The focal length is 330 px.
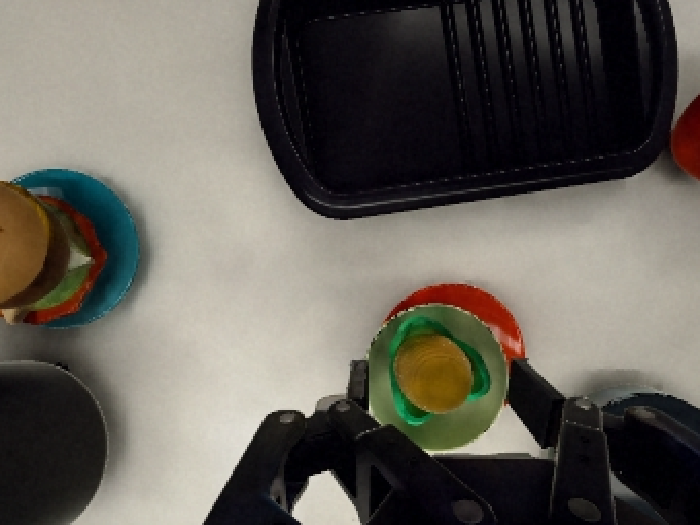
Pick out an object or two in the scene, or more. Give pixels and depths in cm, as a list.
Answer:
- toy hamburger (40, 258): 19.0 cm
- black ridged baking tray (575, 75): 23.5 cm
- yellow-brown toy food (431, 386): 13.0 cm
- black saucepan (36, 470): 16.3 cm

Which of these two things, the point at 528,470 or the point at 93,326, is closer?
the point at 528,470

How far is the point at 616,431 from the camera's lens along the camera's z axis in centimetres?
9.4

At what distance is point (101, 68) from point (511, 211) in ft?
0.94

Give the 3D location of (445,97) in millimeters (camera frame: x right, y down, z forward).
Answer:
(70, -105, 239)

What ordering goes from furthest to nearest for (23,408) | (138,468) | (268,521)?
(138,468) → (23,408) → (268,521)

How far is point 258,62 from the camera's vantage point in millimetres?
220

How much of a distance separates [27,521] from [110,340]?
10.3cm

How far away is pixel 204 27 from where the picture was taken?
26.1cm

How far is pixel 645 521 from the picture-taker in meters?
0.06

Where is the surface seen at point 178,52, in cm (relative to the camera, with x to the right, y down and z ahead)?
(-10.7, -13.0, 26.0)

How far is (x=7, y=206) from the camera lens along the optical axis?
18.6 centimetres

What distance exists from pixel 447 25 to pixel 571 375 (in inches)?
9.92

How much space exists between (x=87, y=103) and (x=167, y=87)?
53 mm

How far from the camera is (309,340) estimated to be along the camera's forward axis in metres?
0.22

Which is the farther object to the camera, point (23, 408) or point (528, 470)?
point (23, 408)

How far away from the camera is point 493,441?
7.88 inches

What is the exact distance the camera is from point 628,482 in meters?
0.09
